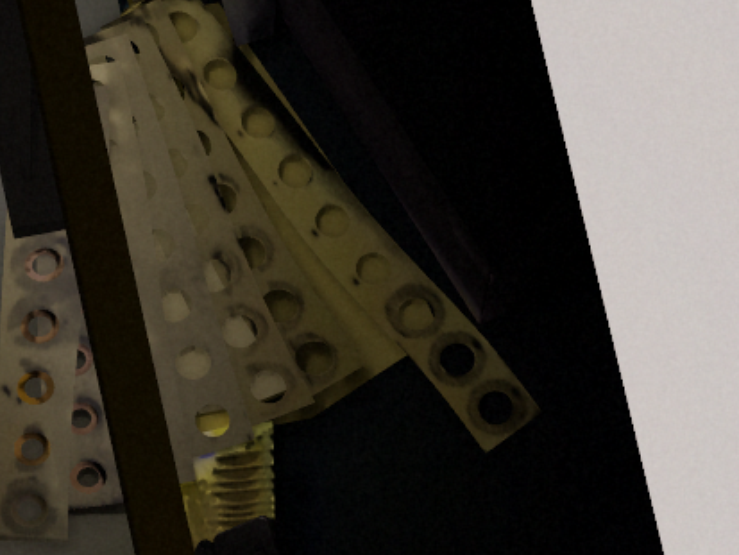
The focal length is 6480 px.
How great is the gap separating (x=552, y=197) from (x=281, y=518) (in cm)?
29.2

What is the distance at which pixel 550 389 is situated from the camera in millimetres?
4522

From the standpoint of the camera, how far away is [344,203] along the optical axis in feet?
14.94

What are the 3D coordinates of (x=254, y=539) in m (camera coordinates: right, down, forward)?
(-0.072, 0.165, 4.085)

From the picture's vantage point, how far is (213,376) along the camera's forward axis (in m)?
4.49

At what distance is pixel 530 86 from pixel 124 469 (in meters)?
0.99

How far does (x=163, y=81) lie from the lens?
14.971 ft

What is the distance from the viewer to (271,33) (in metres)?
4.58

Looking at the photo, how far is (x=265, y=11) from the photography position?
4582 millimetres

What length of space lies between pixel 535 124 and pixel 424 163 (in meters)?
0.08

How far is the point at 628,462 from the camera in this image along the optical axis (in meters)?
4.51

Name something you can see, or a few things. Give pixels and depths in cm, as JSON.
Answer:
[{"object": "long yellow strip", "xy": [346, 260], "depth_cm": 453.8}]

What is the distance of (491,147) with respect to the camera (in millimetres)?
4446

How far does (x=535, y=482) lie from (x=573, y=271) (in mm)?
155

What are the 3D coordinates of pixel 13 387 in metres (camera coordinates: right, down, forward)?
(-0.247, 0.076, 4.486)
